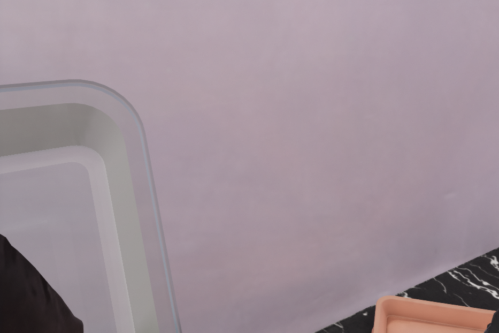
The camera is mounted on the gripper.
Estimate the gripper-frame move that brings the fingertips to the surface at [481, 317]. Answer: To land the fingertips on the surface at [481, 317], translate the gripper 218 mm right, 145 mm down and 357 mm forward.
left or right for the surface at [415, 306] Answer: In this image, the surface at [415, 306] sits on the gripper's right.
gripper cam: up or down to line up with the surface at [354, 320]? Answer: In the wrist camera image, pointing straight at the surface at [354, 320] requires the gripper to move down.
I need to line up with the surface at [354, 320]. How far sideways? Answer: Compared with the fingertips, the surface at [354, 320] sits off to the side by 94 mm right.
